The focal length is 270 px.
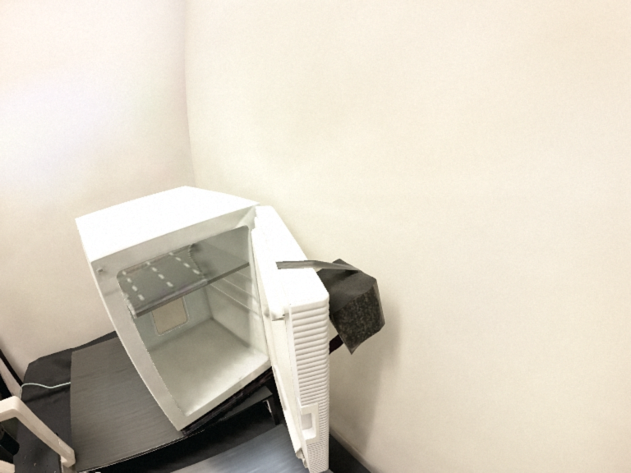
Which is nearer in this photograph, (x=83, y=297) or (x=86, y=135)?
(x=86, y=135)

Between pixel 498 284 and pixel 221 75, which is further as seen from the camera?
pixel 221 75

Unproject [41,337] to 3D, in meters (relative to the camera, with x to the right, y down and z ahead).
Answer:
(-1.308, 0.480, 0.758)

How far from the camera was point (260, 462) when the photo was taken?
0.45 meters

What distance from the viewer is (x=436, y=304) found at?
302 mm

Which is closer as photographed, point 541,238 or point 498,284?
point 541,238

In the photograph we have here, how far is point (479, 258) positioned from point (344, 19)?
1.107ft

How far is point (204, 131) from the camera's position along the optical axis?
84.7 cm

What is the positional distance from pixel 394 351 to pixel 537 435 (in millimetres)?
258

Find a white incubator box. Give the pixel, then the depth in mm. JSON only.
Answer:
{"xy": [199, 339], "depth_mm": 726}

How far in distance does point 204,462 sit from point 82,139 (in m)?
1.17

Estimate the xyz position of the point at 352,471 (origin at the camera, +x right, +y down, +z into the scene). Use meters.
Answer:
(0.097, 0.623, 0.527)

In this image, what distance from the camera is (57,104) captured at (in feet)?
2.08

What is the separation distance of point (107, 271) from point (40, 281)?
99.1cm

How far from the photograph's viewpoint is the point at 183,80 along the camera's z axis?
946 millimetres

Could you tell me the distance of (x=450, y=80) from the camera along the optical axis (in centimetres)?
21.2

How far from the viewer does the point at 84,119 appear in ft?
2.41

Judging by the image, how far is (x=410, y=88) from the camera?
25.0 cm
